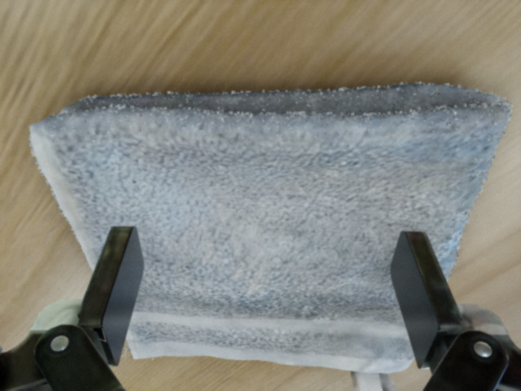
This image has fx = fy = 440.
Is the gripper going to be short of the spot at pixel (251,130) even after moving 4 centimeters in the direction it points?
no
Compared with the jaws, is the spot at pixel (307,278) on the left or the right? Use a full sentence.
The side of the gripper that the spot at pixel (307,278) is on is the right.
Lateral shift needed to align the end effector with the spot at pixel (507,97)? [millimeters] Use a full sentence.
The side-to-side move that centers the gripper on the spot at pixel (507,97) is 96 millimeters right.
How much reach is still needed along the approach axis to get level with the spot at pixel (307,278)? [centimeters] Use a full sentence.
To be level with the spot at pixel (307,278), the gripper must still advance 2.3 centimeters.
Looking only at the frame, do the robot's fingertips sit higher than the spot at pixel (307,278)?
Yes.
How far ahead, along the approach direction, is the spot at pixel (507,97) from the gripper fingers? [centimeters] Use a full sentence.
In the pointing direction, the distance still to close between the jaws and the spot at pixel (507,97) is 4.6 centimeters.
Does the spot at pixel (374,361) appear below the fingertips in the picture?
Yes.
